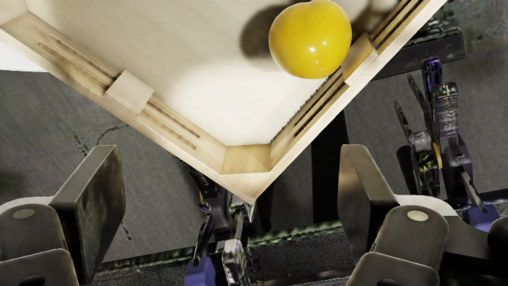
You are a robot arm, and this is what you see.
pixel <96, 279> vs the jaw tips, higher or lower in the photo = lower
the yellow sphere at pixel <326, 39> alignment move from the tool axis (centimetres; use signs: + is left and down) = [-5.8, -0.5]
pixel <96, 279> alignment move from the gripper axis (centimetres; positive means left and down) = [15.2, 24.3]
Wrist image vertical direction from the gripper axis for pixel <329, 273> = down
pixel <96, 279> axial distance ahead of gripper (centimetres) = 27.3
